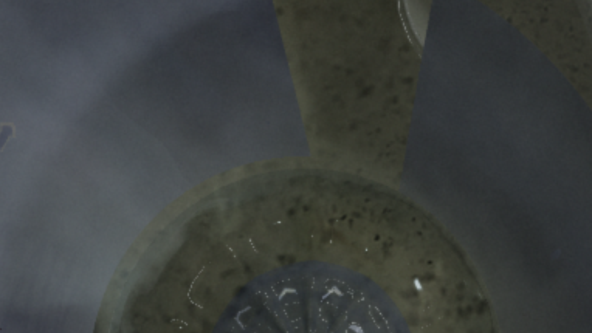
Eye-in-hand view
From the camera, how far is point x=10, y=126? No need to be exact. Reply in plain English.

Maybe 13 cm.

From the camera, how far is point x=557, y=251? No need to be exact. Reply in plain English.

Maybe 14 cm.

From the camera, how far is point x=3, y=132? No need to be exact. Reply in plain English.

Maybe 13 cm.

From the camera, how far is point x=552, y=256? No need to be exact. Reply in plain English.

Maybe 14 cm.

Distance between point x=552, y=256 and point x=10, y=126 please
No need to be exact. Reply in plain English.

approx 7 cm

